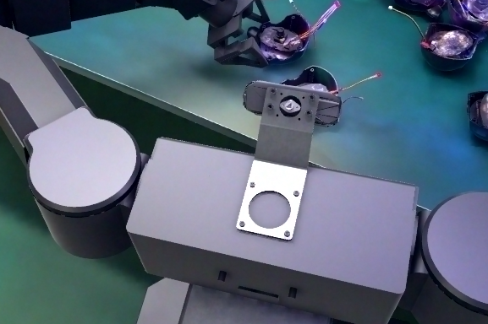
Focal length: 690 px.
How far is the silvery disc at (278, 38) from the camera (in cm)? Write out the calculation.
True size ≈ 6.4 cm
Endpoints: (263, 31), (297, 48)
Apparent size = √((297 − 263)² + (48 − 31)²) = 38 px
Depth = focal length × true size / apparent size = 690 × 6.4 / 38 = 116.2 cm
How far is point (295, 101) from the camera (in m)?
0.66
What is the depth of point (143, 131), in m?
2.01
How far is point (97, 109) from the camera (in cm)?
206.8
